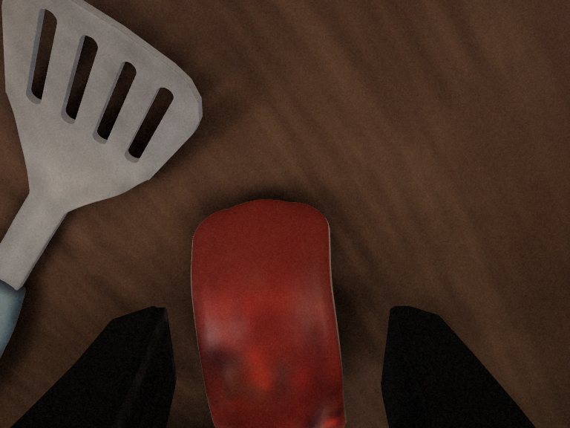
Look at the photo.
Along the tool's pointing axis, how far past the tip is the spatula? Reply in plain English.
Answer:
Roughly 0.4 in.
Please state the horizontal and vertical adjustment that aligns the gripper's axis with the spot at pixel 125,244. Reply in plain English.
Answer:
You'd move 1.5 in left and 0.8 in up.
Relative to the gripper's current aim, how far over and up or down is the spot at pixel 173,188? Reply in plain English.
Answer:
1.0 in left and 1.3 in up.
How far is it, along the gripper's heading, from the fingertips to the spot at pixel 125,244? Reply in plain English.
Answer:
Something like 0.5 in.
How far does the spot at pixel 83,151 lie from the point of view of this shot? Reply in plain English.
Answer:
That's 3.5 in.
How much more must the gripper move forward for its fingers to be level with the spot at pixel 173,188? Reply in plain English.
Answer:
0.5 in or so.
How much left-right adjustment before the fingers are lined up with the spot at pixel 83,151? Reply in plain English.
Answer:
Close to 1.6 in left.
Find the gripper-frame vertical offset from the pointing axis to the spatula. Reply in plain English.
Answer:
Estimate: 1.7 in up.
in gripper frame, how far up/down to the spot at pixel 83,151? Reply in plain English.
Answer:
It's 1.7 in up.
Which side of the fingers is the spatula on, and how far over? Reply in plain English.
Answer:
Maybe 1.7 in left.
